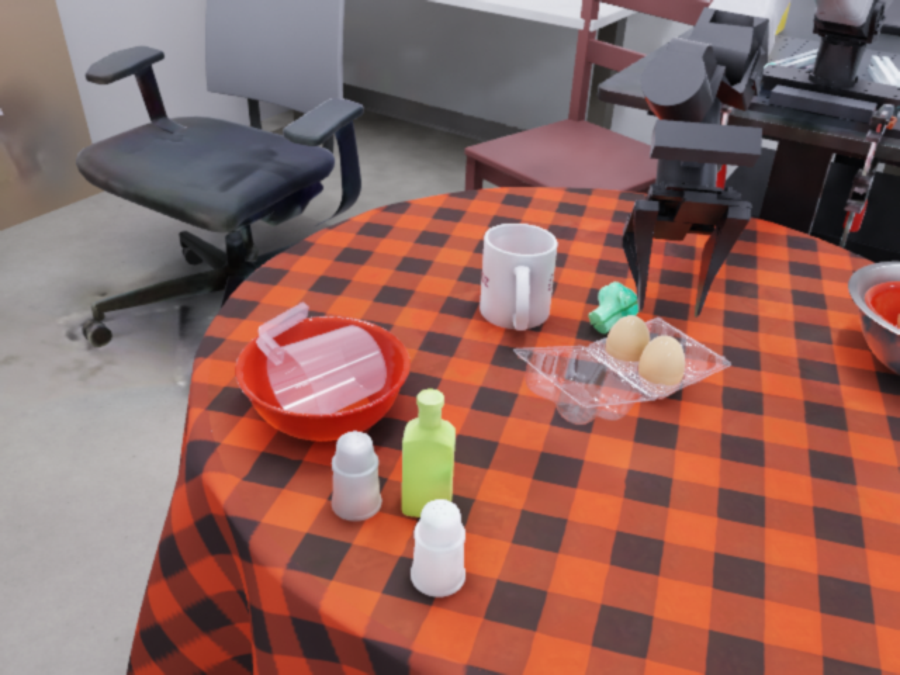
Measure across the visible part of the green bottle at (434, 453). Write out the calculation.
Physical size ≈ 4.2 cm
Endpoints: (402, 453), (454, 453)
Size in pixels = 454 - 402 = 52 px
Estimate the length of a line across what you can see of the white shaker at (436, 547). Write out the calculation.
Physical size ≈ 3.6 cm
Endpoints: (415, 547), (463, 547)
Size in pixels = 463 - 415 = 48 px
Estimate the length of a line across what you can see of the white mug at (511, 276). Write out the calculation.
Physical size ≈ 8.0 cm
Endpoints: (482, 274), (553, 279)
Size in pixels = sqrt((553 - 482)^2 + (279 - 274)^2) = 71 px
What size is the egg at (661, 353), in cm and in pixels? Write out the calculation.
Physical size ≈ 4.7 cm
Endpoints: (661, 336), (661, 383)
Size in pixels = 383 - 336 = 47 px
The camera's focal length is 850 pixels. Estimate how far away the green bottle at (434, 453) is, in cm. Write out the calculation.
Distance from the camera = focal length * physical size / size in pixels = 850 * 4.2 / 52 = 68.7 cm
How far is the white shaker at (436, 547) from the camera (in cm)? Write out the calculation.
Distance from the camera = focal length * physical size / size in pixels = 850 * 3.6 / 48 = 63.8 cm
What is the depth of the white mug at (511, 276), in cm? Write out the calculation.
Distance from the camera = focal length * physical size / size in pixels = 850 * 8.0 / 71 = 95.8 cm
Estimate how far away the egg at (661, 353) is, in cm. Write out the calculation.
Distance from the camera = focal length * physical size / size in pixels = 850 * 4.7 / 47 = 85.0 cm
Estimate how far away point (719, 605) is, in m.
0.654
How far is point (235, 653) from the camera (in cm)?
85.7
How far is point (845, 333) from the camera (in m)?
0.991
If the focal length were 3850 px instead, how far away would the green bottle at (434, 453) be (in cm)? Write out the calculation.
Distance from the camera = focal length * physical size / size in pixels = 3850 * 4.2 / 52 = 311.0 cm
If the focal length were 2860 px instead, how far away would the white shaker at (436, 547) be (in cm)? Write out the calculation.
Distance from the camera = focal length * physical size / size in pixels = 2860 * 3.6 / 48 = 214.5 cm
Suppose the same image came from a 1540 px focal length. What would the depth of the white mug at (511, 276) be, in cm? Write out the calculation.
Distance from the camera = focal length * physical size / size in pixels = 1540 * 8.0 / 71 = 173.5 cm
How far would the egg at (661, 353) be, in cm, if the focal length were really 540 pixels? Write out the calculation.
Distance from the camera = focal length * physical size / size in pixels = 540 * 4.7 / 47 = 54.0 cm
